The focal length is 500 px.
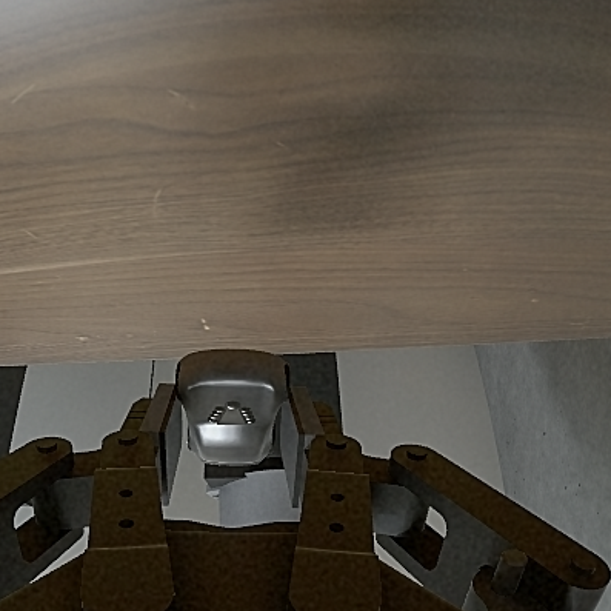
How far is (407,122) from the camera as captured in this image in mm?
192

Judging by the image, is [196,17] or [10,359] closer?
[196,17]

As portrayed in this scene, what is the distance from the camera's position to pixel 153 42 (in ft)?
0.503

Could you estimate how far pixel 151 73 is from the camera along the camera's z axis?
0.164 metres

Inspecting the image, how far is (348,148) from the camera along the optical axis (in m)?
0.202

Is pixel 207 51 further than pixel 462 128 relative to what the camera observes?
No

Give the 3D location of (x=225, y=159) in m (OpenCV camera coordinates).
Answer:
(-0.032, -0.061, 0.201)

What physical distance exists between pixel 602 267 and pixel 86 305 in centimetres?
31.5

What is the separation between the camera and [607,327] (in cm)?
33.5

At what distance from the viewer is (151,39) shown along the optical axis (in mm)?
152

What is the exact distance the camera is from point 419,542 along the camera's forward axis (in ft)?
0.351

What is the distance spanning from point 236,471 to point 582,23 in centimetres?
50.3

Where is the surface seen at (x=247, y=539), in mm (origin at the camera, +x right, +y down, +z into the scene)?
(-9, 39, 78)

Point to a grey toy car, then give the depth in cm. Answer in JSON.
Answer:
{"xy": [248, 397], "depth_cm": 13.9}

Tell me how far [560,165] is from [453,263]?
8.2 centimetres

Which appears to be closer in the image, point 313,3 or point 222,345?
point 313,3

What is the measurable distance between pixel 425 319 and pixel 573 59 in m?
0.185

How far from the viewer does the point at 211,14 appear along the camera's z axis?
0.485 feet
